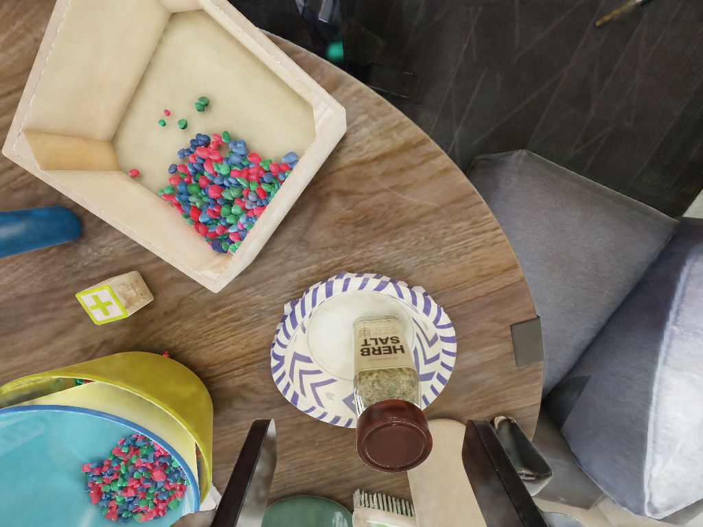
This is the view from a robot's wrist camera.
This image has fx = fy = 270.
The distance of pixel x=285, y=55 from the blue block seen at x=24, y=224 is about 21.0 cm.
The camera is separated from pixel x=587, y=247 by 91.2 cm.
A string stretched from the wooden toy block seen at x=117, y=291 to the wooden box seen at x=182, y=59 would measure 17.4 cm.
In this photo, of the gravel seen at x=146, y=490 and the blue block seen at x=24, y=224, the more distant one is the gravel.
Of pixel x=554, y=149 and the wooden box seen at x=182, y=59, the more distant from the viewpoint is pixel x=554, y=149.
